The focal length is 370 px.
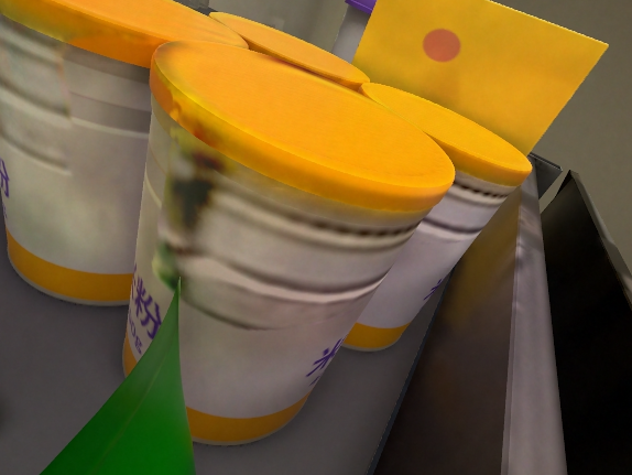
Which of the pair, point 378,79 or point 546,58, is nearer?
point 546,58

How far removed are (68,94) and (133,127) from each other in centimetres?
2.2

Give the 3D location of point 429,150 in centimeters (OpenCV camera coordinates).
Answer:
(4.0, -3.0, 13.1)

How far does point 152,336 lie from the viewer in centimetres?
13.2

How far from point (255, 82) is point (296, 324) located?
0.256 ft

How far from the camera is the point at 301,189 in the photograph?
0.281 feet

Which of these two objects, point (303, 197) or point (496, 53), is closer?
point (303, 197)

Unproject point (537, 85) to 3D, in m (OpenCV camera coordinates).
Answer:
(0.129, -0.088, 0.220)

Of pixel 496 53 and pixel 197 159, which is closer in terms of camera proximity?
pixel 197 159

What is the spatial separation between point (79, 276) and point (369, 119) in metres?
0.153

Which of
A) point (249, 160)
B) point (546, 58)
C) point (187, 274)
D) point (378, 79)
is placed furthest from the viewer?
point (378, 79)

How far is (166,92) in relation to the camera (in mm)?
91

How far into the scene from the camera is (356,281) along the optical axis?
4.46 inches

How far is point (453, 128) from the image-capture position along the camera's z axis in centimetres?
19.4

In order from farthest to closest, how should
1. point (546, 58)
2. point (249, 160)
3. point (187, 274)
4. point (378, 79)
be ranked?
point (378, 79) > point (546, 58) > point (187, 274) > point (249, 160)

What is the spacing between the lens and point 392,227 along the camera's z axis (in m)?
0.103

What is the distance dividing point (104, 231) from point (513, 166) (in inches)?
7.38

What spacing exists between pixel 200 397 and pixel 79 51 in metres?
0.128

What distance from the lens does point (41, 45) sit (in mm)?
121

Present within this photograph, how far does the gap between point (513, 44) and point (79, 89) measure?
0.226m

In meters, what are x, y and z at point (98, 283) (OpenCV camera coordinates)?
(-0.109, 0.023, 0.180)

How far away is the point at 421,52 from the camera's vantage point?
0.810 feet

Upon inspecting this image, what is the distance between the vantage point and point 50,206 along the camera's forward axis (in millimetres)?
154
